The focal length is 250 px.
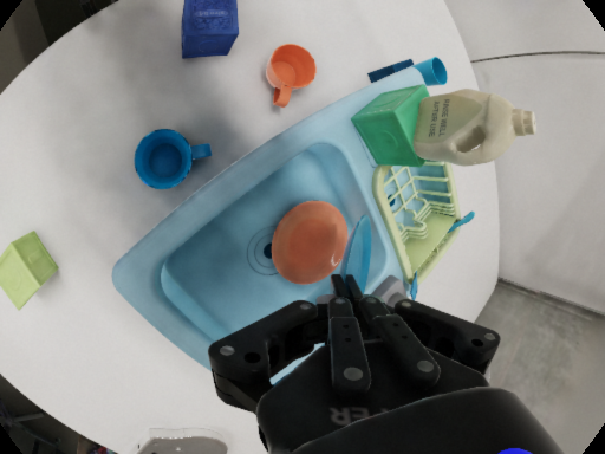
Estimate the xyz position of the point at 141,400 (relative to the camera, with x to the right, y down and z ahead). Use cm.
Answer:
(-24.4, 26.2, 25.5)

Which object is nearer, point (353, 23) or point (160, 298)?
point (160, 298)

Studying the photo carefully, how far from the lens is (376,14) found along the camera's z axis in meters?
0.302

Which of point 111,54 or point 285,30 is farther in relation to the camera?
point 285,30

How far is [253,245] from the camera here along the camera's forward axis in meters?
0.257

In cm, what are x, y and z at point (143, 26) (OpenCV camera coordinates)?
(-17.8, -22.4, 17.2)

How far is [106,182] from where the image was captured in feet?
0.659

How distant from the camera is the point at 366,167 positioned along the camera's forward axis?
0.748 ft

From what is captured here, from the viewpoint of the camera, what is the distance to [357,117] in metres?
0.196

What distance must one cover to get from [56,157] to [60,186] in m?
0.032

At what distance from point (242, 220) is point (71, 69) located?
27.2 cm

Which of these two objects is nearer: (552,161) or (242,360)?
(242,360)

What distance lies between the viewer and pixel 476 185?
21.59 inches

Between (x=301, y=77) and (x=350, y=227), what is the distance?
19.5 centimetres

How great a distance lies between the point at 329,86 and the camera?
11.66 inches

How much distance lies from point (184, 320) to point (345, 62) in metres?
0.371

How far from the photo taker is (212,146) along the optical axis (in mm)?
248
